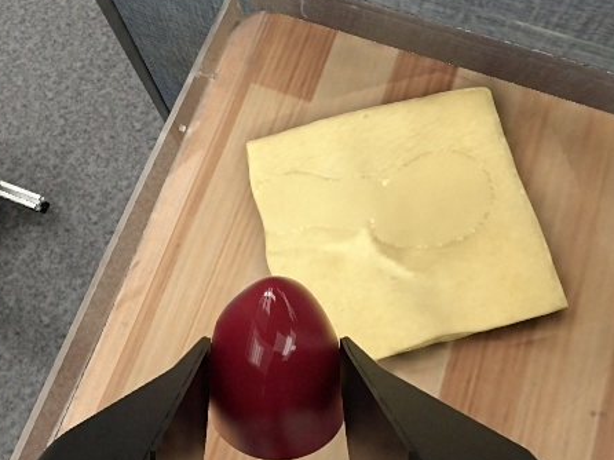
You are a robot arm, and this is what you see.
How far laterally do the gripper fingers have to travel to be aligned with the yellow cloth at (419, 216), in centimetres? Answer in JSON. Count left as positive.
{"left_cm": -6.2}

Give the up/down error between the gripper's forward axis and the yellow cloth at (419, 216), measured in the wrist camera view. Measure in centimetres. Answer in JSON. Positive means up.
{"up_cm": 3.5}

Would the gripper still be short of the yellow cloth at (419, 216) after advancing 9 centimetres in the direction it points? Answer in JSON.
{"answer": false}

